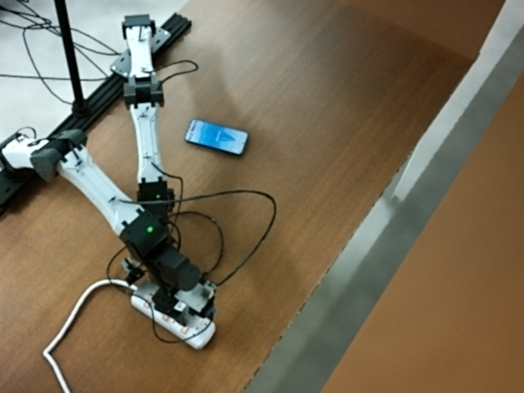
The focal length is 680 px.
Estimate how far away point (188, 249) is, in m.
1.68
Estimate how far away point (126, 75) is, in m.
1.85
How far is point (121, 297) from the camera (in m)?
1.61
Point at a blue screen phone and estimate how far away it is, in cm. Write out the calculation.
Pixel: (228, 138)
Edge pixels: (188, 130), (245, 145)
Span in the image = sqrt((245 - 188)**2 + (145 - 130)**2) = 59 px
Actual span ~ 15.9 cm
Depth = focal length * actual span / span in the image = 680 * 15.9 / 59 = 183.3 cm
